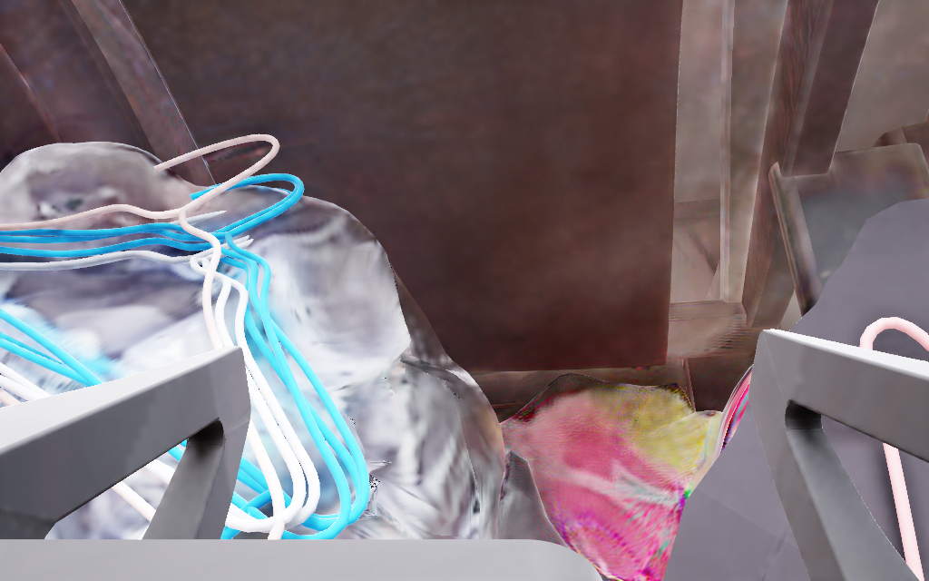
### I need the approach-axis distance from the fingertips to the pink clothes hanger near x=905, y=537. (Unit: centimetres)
The pink clothes hanger near x=905, y=537 is 12.5 cm ahead.

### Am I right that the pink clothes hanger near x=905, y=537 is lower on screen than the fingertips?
Yes.

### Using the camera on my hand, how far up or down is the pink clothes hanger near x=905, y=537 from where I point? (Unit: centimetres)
I'd say 15.8 cm down.

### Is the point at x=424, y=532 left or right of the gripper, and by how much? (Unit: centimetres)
I'd say 3.0 cm to the left.

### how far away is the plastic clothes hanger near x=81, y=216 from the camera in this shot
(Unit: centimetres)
Maybe 45.8 cm.

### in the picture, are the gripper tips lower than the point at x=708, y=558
No.

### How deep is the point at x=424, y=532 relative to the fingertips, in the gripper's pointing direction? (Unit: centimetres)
22.4 cm or so.

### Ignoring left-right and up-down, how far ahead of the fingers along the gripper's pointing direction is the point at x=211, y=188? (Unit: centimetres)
Approx. 35.9 cm.

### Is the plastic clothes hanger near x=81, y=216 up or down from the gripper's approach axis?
Shift down.

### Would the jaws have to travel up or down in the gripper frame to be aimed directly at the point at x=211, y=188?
Move the gripper down.

